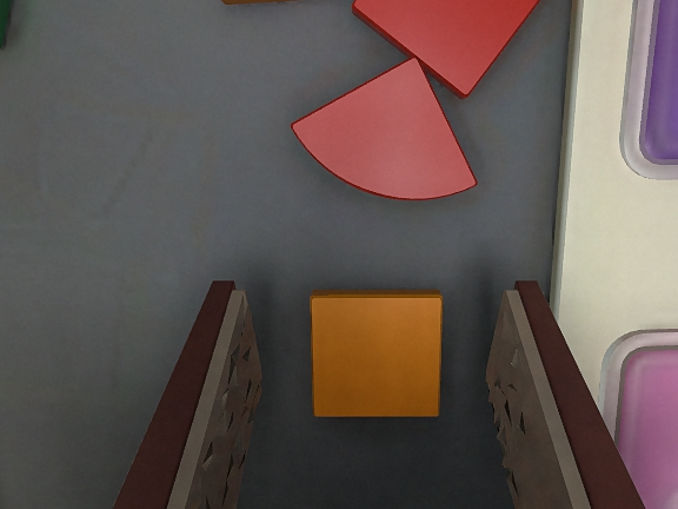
Find the distance between the orange square tile at (x=400, y=332) and the camera. (in inches)
=> 4.0 inches
If you measured straight from the orange square tile at (x=400, y=332) to the red curved tile at (x=412, y=130) with a ruler, what would you get (inches)?
=> 1.5 inches
If I'm looking through this camera, how far away is the red curved tile at (x=412, y=130) (inches)?
=> 3.7 inches
Find the distance between the point at (x=324, y=317) and the camera. (in inches)
=> 4.0 inches
